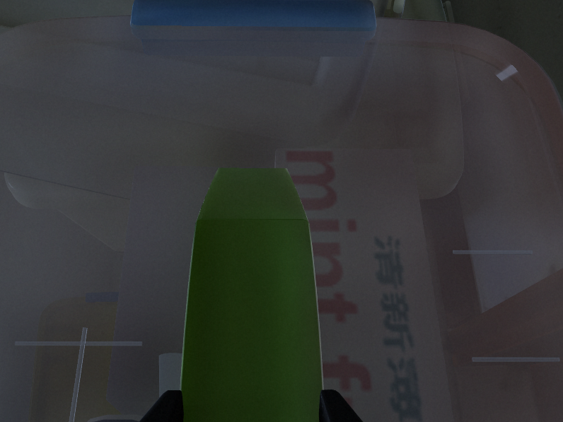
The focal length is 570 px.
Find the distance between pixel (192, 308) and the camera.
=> 117 mm
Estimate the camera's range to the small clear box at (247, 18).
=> 193 mm
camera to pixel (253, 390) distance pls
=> 109 mm
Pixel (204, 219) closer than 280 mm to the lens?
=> Yes
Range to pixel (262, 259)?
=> 123 mm
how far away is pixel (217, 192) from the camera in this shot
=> 140 mm
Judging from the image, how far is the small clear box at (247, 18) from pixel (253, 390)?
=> 130 mm
